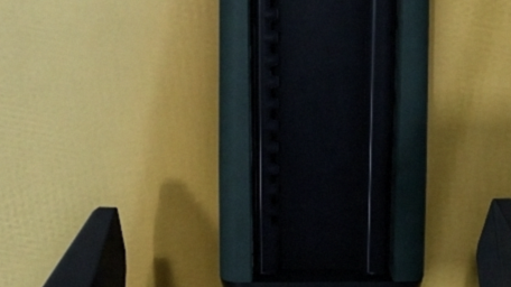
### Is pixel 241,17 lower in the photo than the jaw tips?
No.

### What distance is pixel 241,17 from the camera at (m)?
Pixel 241,17 has a depth from the camera of 0.127m.

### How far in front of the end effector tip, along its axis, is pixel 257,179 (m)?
Counting only the direction the gripper points, pixel 257,179 is ahead of the jaw tips by 0.012m.

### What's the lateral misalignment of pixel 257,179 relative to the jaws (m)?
In the left-right direction, pixel 257,179 is displaced from the claw by 0.007m left.

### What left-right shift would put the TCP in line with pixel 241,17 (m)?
The left/right gap between the gripper fingers and pixel 241,17 measures 0.009m left.

